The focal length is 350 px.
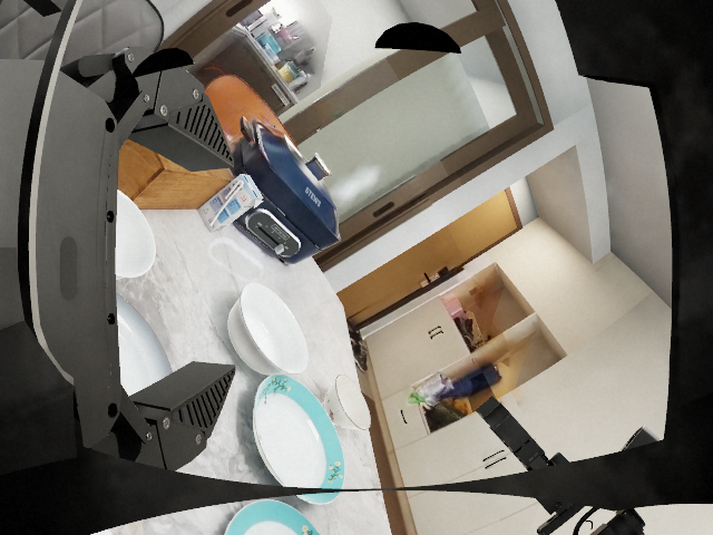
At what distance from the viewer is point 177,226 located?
0.515 metres

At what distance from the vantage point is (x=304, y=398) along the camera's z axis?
21.21 inches

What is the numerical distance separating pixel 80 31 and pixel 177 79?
66.3 centimetres

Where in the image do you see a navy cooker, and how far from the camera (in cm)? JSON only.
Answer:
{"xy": [294, 162], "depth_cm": 69.1}

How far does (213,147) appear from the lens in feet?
0.496

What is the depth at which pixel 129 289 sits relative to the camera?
1.162 feet

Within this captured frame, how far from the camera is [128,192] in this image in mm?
405

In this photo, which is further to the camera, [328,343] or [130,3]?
[328,343]

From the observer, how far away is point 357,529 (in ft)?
1.497

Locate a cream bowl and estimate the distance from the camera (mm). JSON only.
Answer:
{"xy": [350, 402], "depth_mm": 648}

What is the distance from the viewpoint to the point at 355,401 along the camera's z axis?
65.0cm

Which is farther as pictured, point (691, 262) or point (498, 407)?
point (498, 407)

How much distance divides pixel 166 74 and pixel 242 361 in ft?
1.473

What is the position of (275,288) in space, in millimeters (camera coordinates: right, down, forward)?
(-174, 44, 738)

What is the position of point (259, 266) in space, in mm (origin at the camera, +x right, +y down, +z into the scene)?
(-206, -1, 720)

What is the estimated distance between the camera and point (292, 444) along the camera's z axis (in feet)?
1.514

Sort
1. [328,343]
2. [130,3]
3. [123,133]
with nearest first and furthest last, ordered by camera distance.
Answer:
[123,133], [130,3], [328,343]

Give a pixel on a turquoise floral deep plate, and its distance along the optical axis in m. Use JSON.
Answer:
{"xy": [302, 431], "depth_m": 0.505}

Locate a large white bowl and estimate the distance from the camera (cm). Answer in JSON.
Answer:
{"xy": [272, 349], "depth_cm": 56.4}

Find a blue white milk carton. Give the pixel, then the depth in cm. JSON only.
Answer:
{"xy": [215, 220], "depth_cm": 59.7}

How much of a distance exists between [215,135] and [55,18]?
63.2 cm

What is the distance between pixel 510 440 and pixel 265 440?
0.307 meters
